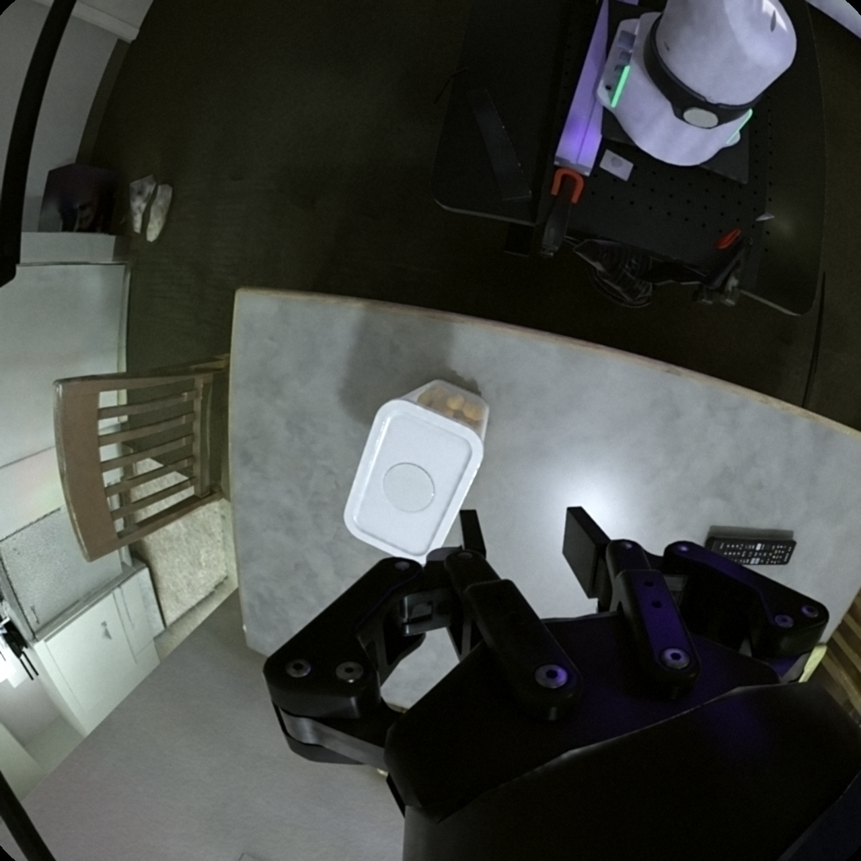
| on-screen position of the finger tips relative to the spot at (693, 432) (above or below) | Below. |
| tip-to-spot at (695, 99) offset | 19.2 cm right, 31.3 cm up, 12.9 cm forward. |
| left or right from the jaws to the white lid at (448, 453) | Left. |
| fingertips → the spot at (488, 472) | 37.9 cm. |
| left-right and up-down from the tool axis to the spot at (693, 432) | 29.6 cm right, 2.0 cm down. |
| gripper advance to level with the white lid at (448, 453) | 21.0 cm. |
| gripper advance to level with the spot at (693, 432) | 30.9 cm. |
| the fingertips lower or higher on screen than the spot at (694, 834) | Higher. |
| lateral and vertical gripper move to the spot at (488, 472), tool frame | 2.9 cm right, 8.7 cm down. |
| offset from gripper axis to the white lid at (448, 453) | 2.7 cm left, 2.1 cm down. |
